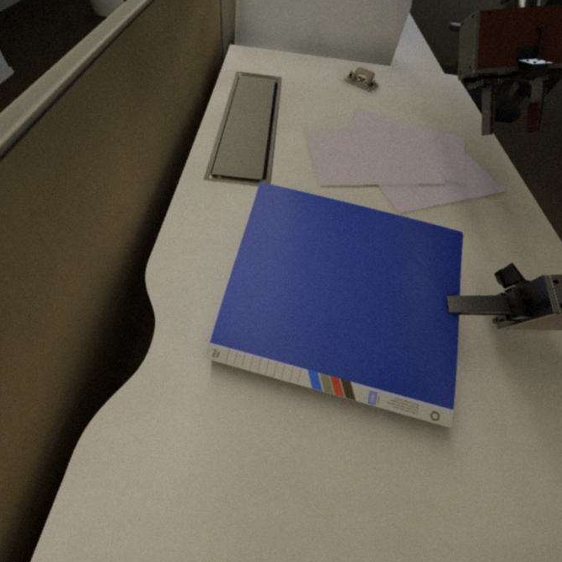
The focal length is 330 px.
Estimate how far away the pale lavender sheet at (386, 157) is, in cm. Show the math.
Physical size ≈ 29.4 cm
Endpoints: (312, 157), (429, 157)
Apparent size = 429 - 312 = 117 px
Distance = focal length * physical size / apparent size = 330 * 29.4 / 117 = 82.9 cm
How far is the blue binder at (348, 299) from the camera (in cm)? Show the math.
Physical size ≈ 31.2 cm
Endpoints: (233, 267), (458, 330)
Apparent size = sqrt((458 - 233)^2 + (330 - 267)^2) = 234 px
Distance = focal length * physical size / apparent size = 330 * 31.2 / 234 = 44.0 cm
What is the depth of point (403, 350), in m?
0.42
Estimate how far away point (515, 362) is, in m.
0.50
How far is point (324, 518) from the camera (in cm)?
36.2
